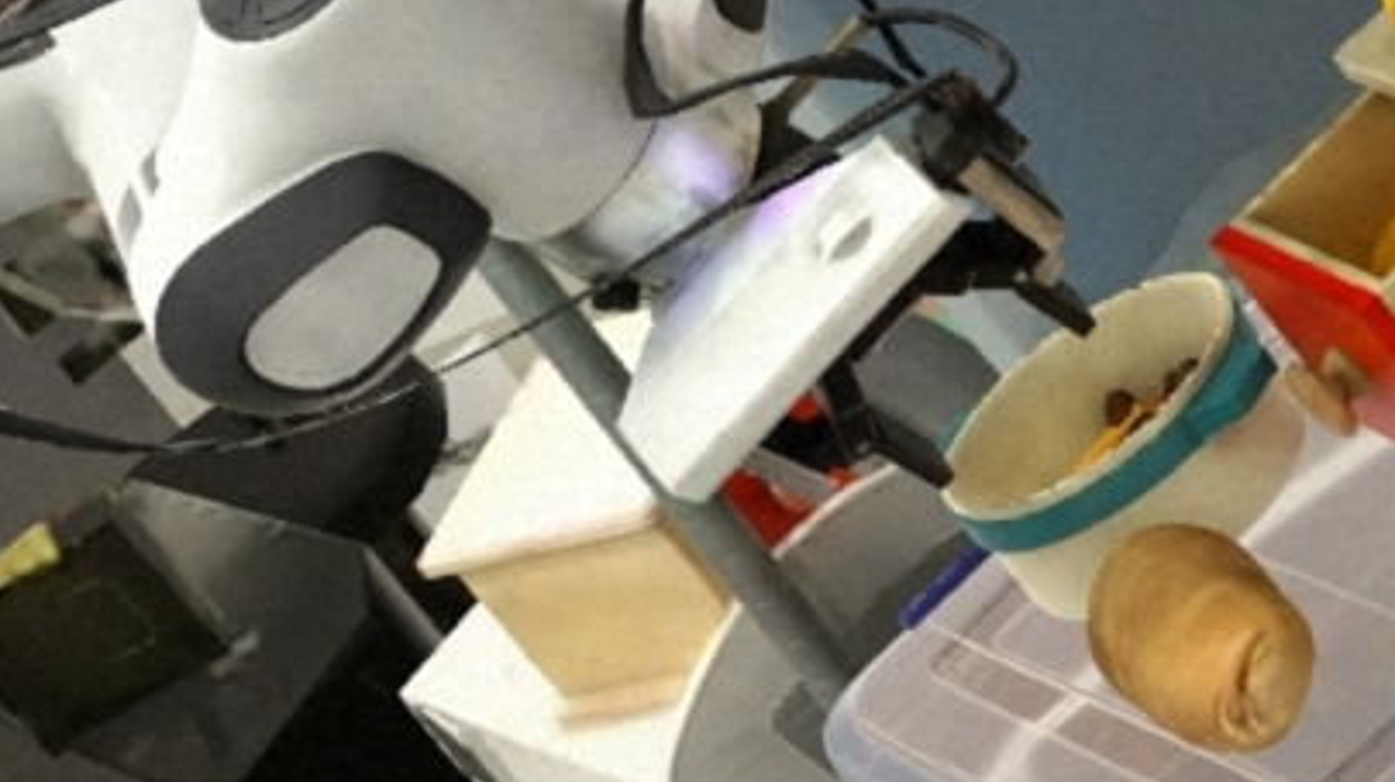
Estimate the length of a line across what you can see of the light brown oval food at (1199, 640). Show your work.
True size: about 6.2 cm
Edges: (1135, 705), (1267, 573)
Size in the image = sqrt((1267 - 1135)^2 + (705 - 573)^2) = 187 px
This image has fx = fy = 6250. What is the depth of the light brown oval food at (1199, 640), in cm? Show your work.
Distance = focal length * true size / size in the image = 6250 * 6.2 / 187 = 207.2 cm
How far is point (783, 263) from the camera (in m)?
1.985
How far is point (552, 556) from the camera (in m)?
2.883
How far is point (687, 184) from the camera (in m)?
2.003
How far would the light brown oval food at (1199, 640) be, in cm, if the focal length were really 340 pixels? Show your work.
Distance = focal length * true size / size in the image = 340 * 6.2 / 187 = 11.3 cm
